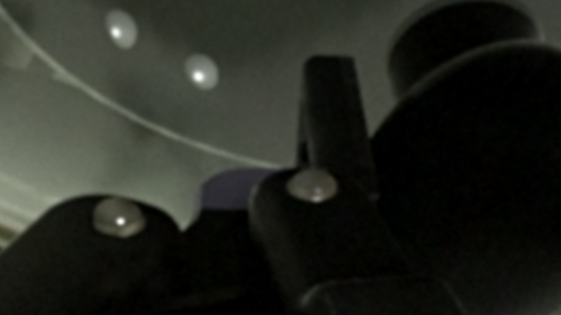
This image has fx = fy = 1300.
Which of the spot at (55,268) and the spot at (327,97) is the camera farther from?
[A] the spot at (55,268)
[B] the spot at (327,97)
B
Work out how far the spot at (503,187) is from the camera's viewpoint.
[A] 83 mm
[B] 271 mm
[C] 150 mm
C
Checking: how far is the spot at (118,249) from my camera right now?
[A] 197 mm
[B] 117 mm
B
What's the camera's distance to the spot at (539,238)?
[A] 302 mm
[B] 573 mm
[C] 1088 mm
[D] 159 mm
D
What distance is there between the spot at (539,238) and the spot at (327,97)?
[A] 12 mm
[B] 31 mm
[C] 19 mm
B
